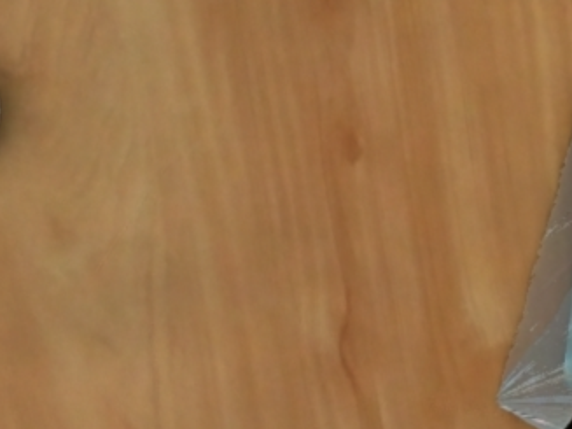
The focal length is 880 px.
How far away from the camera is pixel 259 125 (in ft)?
0.87

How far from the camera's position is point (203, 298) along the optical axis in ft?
0.85

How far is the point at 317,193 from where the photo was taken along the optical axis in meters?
0.27

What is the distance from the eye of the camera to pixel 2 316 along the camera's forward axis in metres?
0.24

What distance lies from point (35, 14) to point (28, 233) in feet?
0.21

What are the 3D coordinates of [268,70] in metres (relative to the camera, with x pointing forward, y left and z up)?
(0.265, 0.006, 0.043)

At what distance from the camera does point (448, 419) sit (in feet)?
0.93

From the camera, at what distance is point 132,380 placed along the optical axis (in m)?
0.25

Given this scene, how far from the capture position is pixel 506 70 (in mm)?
288

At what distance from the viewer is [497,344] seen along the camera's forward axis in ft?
0.94

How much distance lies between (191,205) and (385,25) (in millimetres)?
80

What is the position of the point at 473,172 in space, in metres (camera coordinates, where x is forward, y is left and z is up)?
(0.285, -0.054, 0.013)

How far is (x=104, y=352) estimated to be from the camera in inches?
9.86

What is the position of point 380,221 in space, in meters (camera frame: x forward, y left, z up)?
(0.276, -0.026, -0.002)
